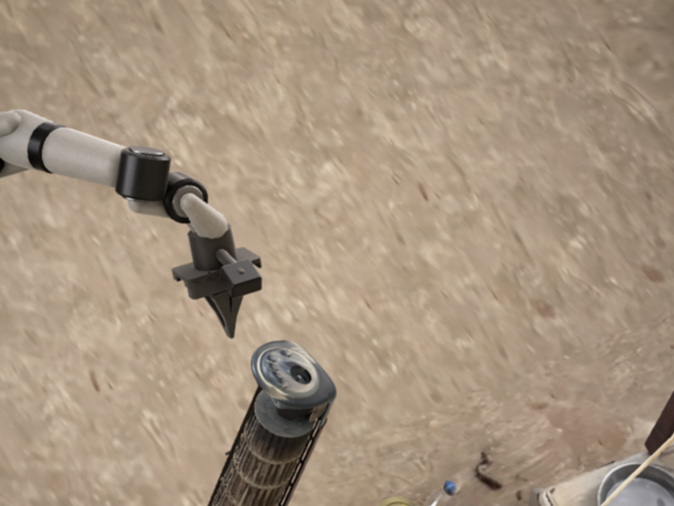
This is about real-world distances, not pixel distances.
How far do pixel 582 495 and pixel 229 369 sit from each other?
0.853 m

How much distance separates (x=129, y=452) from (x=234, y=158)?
2.264 ft

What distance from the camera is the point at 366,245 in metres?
6.114

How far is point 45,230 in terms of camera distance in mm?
5979

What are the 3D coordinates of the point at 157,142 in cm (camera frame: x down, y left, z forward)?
(-20.5, 33.4, 614.8)

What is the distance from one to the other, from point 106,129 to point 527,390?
0.923 meters

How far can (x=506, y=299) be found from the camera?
6112 mm

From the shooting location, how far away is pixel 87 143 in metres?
4.177

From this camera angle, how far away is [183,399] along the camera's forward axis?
583.2cm

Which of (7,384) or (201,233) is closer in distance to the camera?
(201,233)

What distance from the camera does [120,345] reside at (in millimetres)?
5870

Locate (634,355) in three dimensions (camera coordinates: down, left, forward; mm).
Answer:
(189, -549, 6100)

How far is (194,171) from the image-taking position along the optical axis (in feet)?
20.106

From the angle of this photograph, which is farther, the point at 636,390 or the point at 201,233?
the point at 636,390

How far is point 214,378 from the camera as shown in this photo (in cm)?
587.2

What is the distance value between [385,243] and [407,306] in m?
0.142

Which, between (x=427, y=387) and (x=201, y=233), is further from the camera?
(x=427, y=387)
